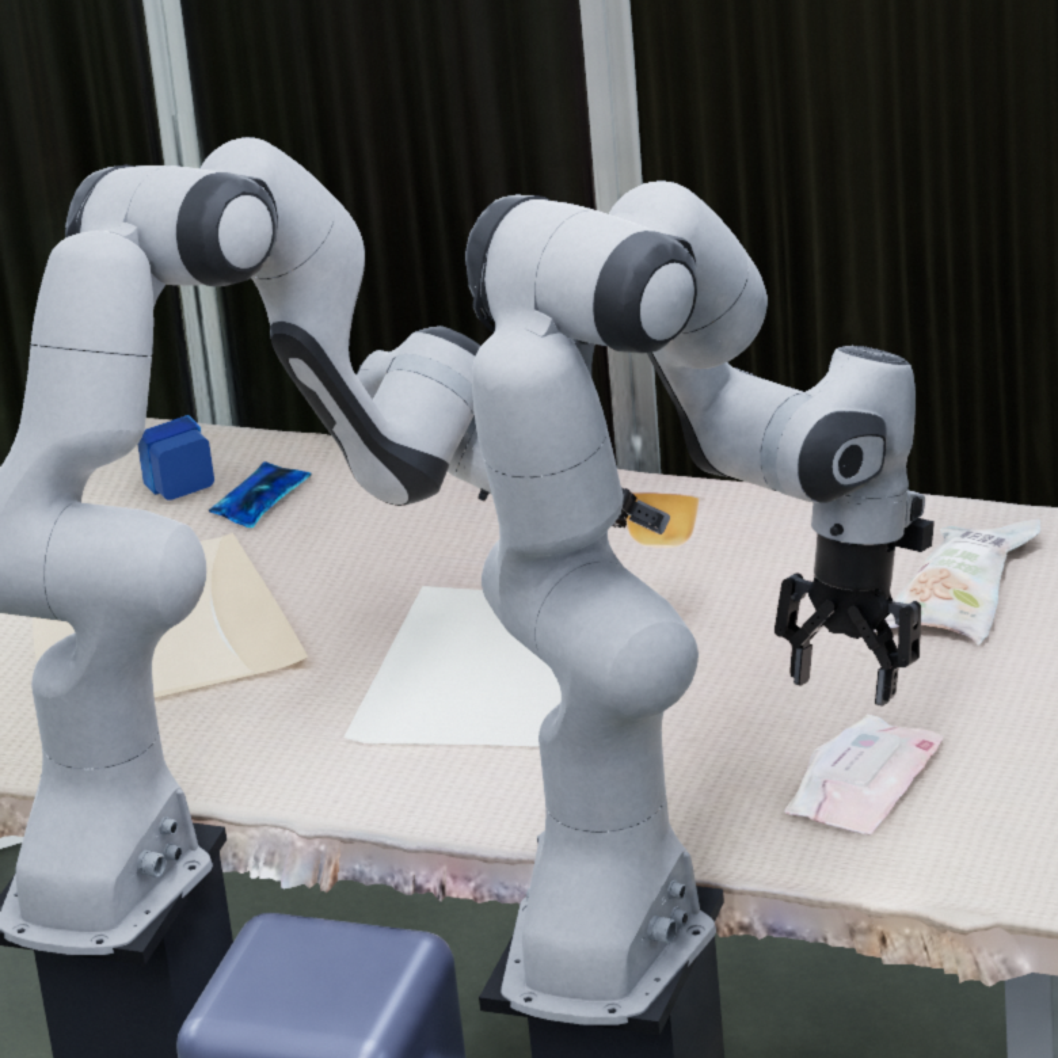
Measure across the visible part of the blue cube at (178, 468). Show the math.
Physical size ~ 8.2 cm
Endpoints: (163, 423), (187, 494)
Apparent size = sqrt((187 - 163)**2 + (494 - 423)**2) = 75 px
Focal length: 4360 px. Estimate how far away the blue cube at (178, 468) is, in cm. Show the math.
Depth = focal length * physical size / apparent size = 4360 * 8.2 / 75 = 476.7 cm
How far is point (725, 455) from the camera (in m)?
4.030
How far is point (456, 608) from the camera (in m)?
4.516
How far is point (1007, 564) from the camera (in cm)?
452.1
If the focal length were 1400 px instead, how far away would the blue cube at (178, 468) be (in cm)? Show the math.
Depth = focal length * physical size / apparent size = 1400 * 8.2 / 75 = 153.1 cm
